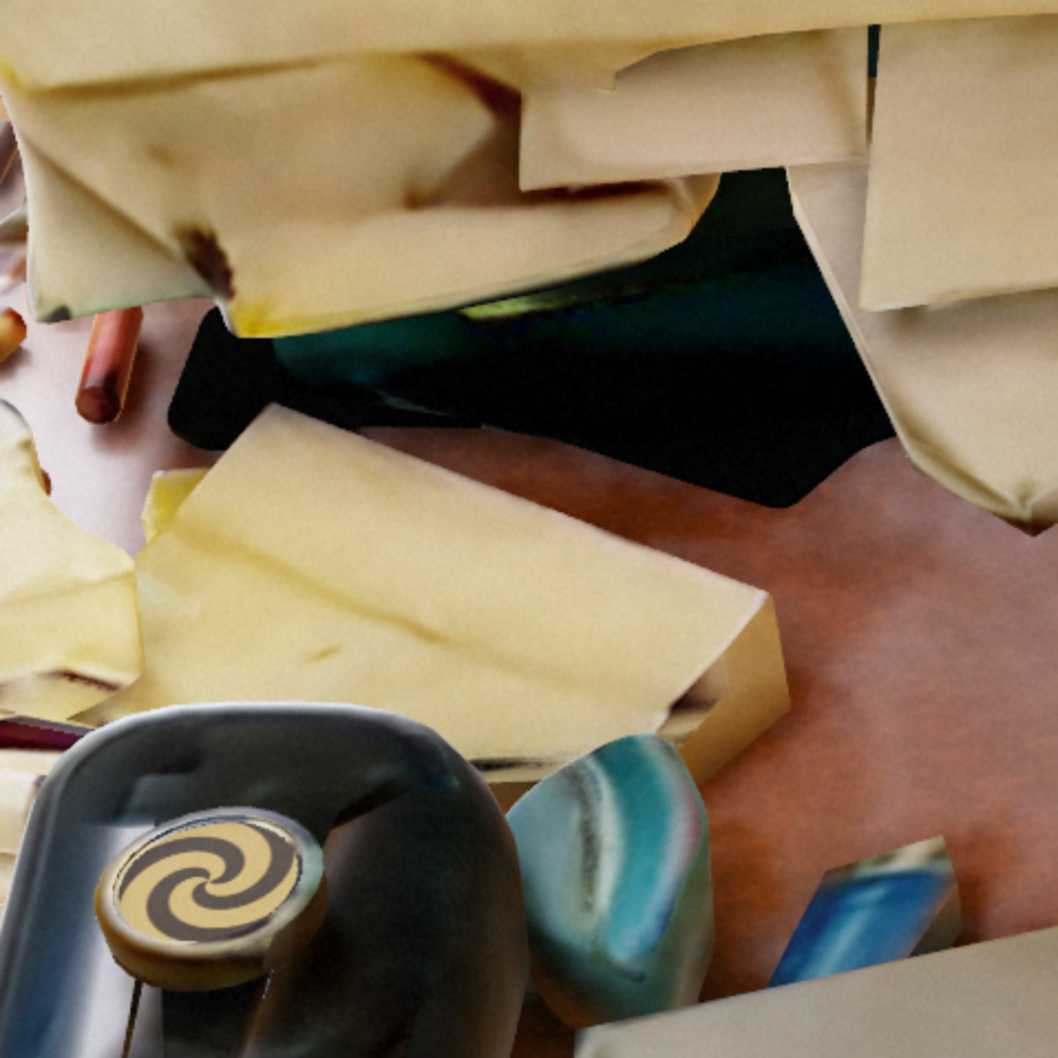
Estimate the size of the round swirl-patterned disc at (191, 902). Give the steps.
Real span ≈ 3.5 cm
Edge pixels: (97, 922), (326, 876)
Span in pixels = √((326 − 97)² + (922 − 876)²) = 234 px
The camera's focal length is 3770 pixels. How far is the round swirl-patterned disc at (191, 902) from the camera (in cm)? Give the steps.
Depth = focal length × real span ÷ span in pixels = 3770 × 3.5 ÷ 234 = 56.4 cm
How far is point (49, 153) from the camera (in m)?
0.735
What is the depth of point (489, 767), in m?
0.676
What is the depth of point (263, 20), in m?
0.705
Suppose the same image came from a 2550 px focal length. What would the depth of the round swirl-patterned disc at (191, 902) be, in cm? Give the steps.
Depth = focal length × real span ÷ span in pixels = 2550 × 3.5 ÷ 234 = 38.1 cm
